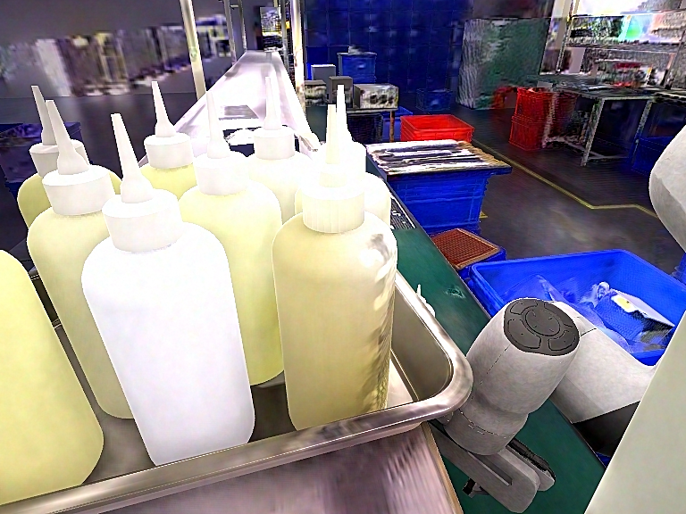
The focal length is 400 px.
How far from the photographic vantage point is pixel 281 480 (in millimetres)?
255

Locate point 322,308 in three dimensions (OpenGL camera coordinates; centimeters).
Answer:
(-1.1, -2.7, -20.9)

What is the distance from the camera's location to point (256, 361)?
1.002ft

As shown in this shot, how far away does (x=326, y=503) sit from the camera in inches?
9.52

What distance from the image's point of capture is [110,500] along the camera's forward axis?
0.198 metres

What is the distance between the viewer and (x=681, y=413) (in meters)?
0.094

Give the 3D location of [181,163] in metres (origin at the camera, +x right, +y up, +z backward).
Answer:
(-0.126, 0.073, -0.311)

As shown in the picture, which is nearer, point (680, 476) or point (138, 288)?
point (680, 476)

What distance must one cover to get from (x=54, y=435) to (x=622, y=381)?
468 millimetres

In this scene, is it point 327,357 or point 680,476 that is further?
point 327,357

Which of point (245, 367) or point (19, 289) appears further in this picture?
point (245, 367)

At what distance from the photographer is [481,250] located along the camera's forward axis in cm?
183.9

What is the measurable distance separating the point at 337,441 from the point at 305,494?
52 mm

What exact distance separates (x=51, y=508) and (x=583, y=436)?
45.8cm

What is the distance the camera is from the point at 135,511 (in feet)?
0.784

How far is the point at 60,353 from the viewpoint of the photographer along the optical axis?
0.230 metres

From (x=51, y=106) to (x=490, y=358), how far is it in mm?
394
